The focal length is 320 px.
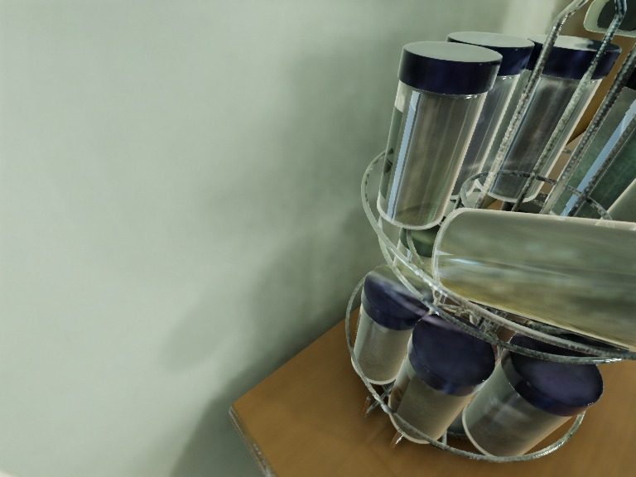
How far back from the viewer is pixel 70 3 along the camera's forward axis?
11.1cm

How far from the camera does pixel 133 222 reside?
0.163m

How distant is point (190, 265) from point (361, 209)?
0.155 metres

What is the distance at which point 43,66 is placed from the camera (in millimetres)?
114

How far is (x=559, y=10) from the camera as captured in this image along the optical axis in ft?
1.141

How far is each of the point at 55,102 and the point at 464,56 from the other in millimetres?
166

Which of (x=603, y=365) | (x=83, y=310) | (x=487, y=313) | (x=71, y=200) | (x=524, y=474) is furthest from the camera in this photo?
(x=603, y=365)

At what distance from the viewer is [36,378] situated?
0.560 ft

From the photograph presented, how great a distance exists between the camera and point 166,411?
0.256m

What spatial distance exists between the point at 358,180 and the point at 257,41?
0.136 metres

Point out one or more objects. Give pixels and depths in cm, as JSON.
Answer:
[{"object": "spice rack", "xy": [587, 137], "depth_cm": 11.8}]

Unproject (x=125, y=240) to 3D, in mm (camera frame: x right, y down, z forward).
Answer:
(-98, 1, 165)

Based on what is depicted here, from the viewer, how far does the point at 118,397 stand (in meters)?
0.216

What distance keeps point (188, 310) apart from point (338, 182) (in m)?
0.142

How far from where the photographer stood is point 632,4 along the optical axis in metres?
0.223

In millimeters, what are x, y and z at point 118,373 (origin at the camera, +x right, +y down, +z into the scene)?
(-126, 85, 205)

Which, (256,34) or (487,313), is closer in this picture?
(487,313)

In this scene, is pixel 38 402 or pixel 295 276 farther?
pixel 295 276
